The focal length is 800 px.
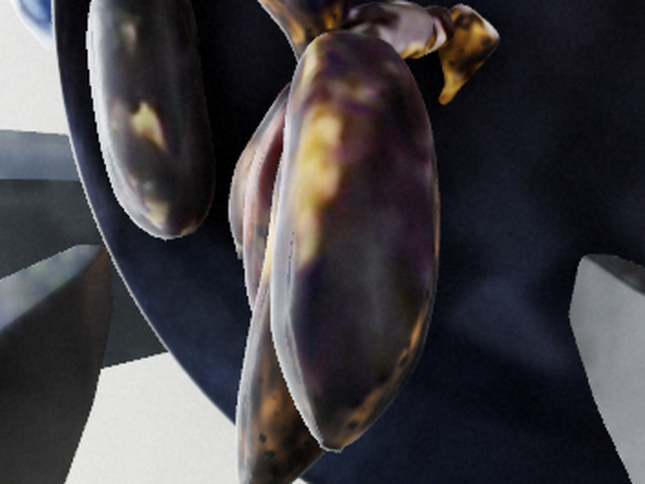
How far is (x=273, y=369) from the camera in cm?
16.0

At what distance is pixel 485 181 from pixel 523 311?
3.5cm

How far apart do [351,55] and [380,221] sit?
0.127ft

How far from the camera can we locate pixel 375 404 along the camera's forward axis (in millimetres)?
128

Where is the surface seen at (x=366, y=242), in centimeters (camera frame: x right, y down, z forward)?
(0.7, 0.0, 13.0)

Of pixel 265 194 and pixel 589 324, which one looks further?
pixel 265 194

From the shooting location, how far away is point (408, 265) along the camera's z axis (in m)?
0.131

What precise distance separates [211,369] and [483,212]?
9.3 cm

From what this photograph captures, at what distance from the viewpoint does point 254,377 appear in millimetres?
164

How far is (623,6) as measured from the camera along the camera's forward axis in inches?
7.48

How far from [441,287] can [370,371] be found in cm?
9.5

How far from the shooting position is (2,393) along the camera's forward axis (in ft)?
0.243

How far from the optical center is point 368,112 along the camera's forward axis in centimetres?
14.3

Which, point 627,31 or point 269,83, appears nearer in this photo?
point 627,31

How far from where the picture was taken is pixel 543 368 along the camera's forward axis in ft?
0.678

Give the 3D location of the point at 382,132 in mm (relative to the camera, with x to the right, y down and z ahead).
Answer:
(11, -19, 141)

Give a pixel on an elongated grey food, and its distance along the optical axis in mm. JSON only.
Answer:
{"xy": [156, 99], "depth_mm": 227}

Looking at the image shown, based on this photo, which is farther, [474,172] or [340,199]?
[474,172]
